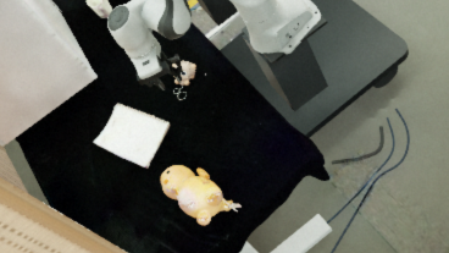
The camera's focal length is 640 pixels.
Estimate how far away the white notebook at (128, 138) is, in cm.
194.6
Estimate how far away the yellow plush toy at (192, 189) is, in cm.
172.6
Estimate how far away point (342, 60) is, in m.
2.449
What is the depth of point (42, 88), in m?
2.025
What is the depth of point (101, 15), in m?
2.298
